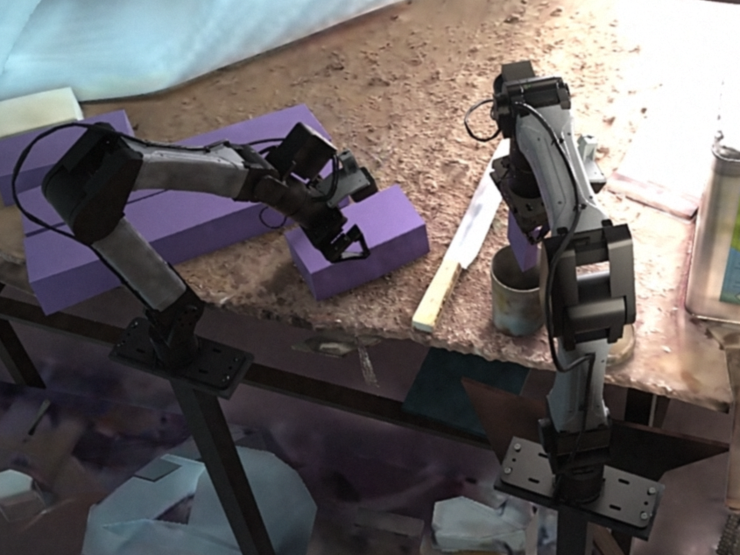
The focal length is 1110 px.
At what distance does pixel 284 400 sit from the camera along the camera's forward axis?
9.002ft

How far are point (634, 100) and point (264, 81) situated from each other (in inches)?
26.84

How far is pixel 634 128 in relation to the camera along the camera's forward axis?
190.6 cm

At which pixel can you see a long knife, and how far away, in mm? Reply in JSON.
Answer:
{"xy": [486, 207], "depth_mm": 1811}

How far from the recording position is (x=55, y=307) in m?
1.77

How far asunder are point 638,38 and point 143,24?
0.92 metres

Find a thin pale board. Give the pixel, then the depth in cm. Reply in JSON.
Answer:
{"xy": [670, 158], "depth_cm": 184.1}

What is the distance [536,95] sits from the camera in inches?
49.65

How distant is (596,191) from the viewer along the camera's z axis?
144.1 cm

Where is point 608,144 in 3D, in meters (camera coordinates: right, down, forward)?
(0.407, -0.228, 1.888)

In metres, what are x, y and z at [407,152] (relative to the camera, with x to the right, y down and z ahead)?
(0.065, -0.217, 1.927)

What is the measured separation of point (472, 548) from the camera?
2.23 metres

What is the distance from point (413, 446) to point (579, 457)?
1.24 metres

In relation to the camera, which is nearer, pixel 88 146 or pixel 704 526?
pixel 88 146

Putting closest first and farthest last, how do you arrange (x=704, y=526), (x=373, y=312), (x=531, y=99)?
(x=531, y=99) < (x=373, y=312) < (x=704, y=526)

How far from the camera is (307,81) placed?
2074mm

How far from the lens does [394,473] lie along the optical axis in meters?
2.59

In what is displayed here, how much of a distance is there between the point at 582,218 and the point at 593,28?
41.00 inches
